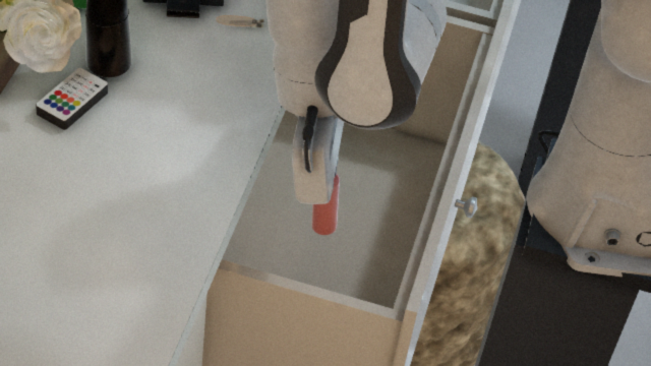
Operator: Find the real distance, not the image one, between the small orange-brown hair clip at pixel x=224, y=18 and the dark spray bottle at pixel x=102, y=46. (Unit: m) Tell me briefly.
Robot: approx 0.18 m
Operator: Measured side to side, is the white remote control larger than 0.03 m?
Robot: yep
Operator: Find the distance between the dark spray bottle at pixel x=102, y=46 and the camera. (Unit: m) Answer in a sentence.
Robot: The camera is 1.65 m from the dark spray bottle at pixel x=102, y=46.
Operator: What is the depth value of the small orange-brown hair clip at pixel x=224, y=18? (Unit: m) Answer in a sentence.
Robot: I'd say 1.77 m.
